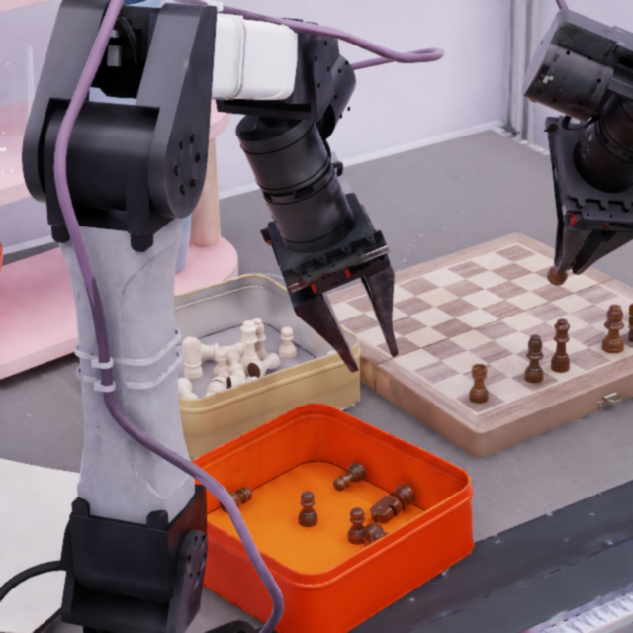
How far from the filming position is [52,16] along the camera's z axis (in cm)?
178.4

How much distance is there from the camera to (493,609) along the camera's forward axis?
4.081ft

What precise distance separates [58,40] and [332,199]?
33.0 centimetres

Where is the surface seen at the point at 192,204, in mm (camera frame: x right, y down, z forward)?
(-73, -66, 1005)

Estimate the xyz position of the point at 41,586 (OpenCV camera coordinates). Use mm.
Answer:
(-204, 199, 1265)

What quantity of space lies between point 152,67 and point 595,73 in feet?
1.394

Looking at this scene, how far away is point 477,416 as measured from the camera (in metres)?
1.443

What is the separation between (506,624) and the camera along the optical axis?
4.016ft

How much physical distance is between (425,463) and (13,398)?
41.5 centimetres

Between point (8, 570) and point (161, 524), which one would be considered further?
point (8, 570)

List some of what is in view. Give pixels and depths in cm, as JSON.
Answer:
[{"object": "dark chess rook", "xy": [478, 395], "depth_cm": 146.0}, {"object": "dark chess bishop", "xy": [531, 375], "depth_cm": 148.8}]

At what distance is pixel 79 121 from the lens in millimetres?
982

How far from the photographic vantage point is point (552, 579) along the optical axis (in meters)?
1.276

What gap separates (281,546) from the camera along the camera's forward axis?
51.96 inches

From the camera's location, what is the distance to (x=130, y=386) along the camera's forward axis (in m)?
1.027

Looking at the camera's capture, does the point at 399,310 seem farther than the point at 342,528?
Yes

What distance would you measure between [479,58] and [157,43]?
1177 mm

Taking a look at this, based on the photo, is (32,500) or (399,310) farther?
(399,310)
